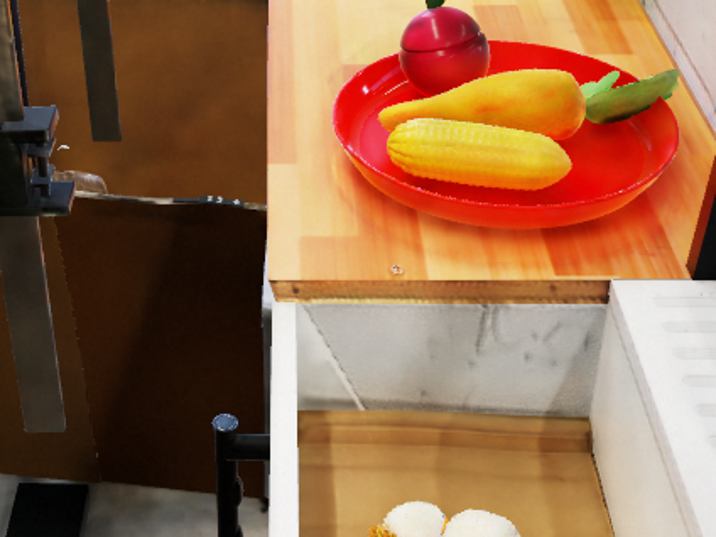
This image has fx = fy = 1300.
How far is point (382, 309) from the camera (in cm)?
62.6
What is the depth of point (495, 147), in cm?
65.1
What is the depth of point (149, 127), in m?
1.48
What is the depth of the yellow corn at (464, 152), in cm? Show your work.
Real span ≈ 9.2 cm
Endpoints: (386, 144), (570, 165)
Span in the image = √((570 − 386)² + (165 − 144)²) = 185 px
Distance = focal length × real span / span in the image = 1300 × 9.2 / 185 = 64.6 cm
